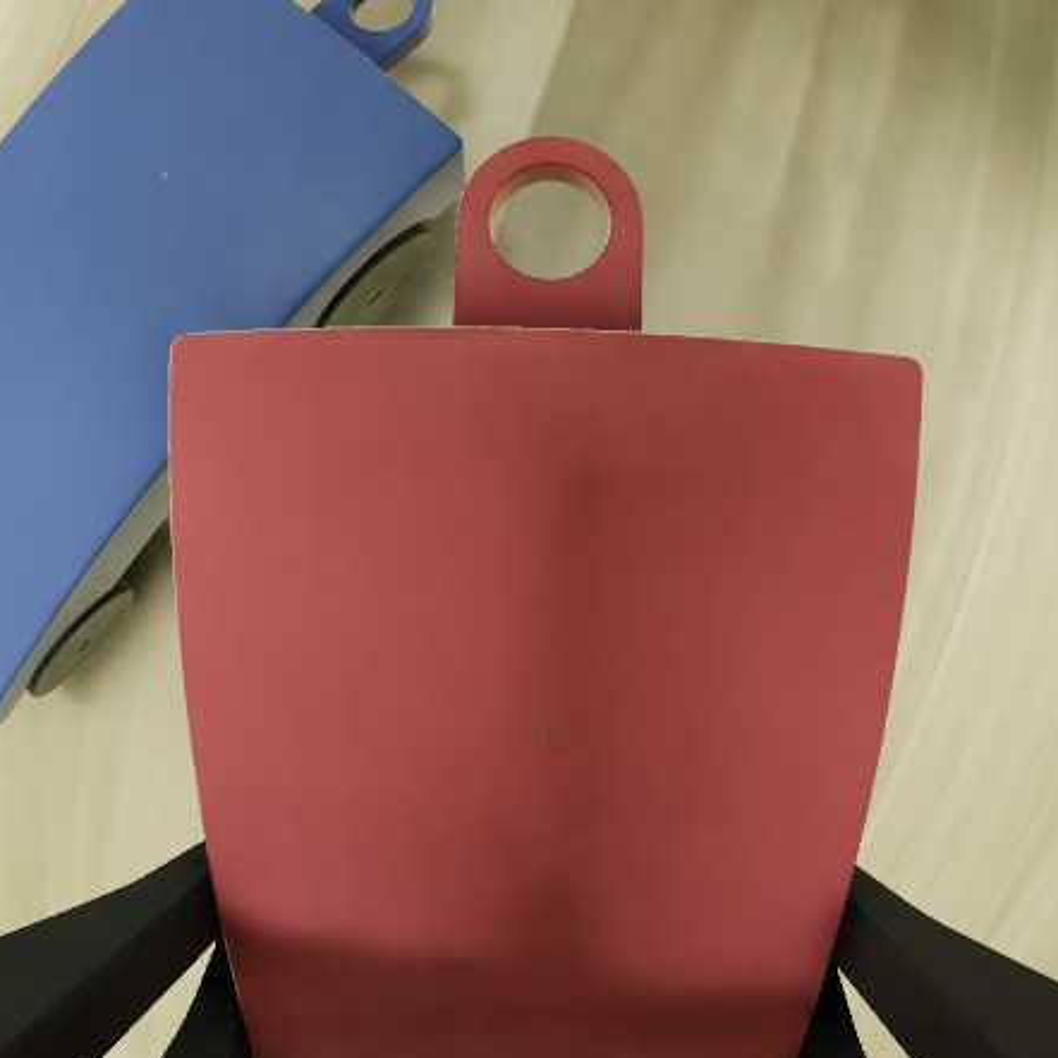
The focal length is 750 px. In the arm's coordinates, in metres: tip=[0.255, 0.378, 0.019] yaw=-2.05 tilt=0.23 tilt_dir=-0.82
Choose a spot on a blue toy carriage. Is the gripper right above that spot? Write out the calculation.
Blue toy carriage: at (199, 163)
Where the gripper would land: (515, 695)
Error right in the image ≈ -0.057 m
Error up in the image ≈ 0.106 m
Image right, in the arm's axes = (cos(yaw), sin(yaw)) = (cos(-2.05), sin(-2.05)) = (-0.461, -0.887)
Image up, in the arm's axes = (-sin(yaw), cos(yaw)) = (0.887, -0.461)
Move = error right × image right + error up × image up = -0.057 × (-0.461, -0.887) + 0.106 × (0.887, -0.461) = (0.120, 0.002) m
Target = tip + move = (0.255, 0.378) + (0.120, 0.002) = (0.375, 0.380) m
Distance to move = √(0.120² + 0.002²) = 0.120 m
Lined up (within 0.02 m)? 0.120 ≥ 0.02, so no
